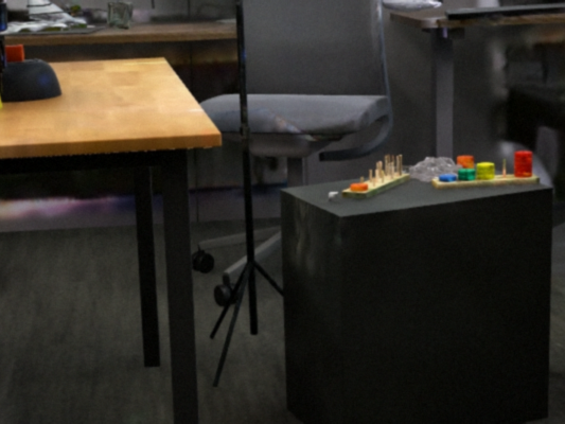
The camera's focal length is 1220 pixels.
### Determine whether pixel 94,307 is positioned at a distance of less than 6 ft from the camera.
No

### distance camera the stacking board at 534,178
I need it in feet. Leave out the unit.
8.4

### which one closer to camera, the wooden pegboard at 382,182 or pixel 319,101?
wooden pegboard at 382,182

### what depth is pixel 312,230 at
I need it in feet. Leave out the unit.
8.1

### Need the closer of pixel 267,91 and pixel 377,183 to the camera.
pixel 377,183

### Checking: how far is pixel 282,205 from my camera right now in feet? Leave out the unit.
8.6

### How far is pixel 165,177 from where the picture was taken in feet? Leave out the unit.
6.1

### I want to know how far pixel 312,230 is from the stacking board at 534,178. I need it in feet. Leave out the unit.
1.6

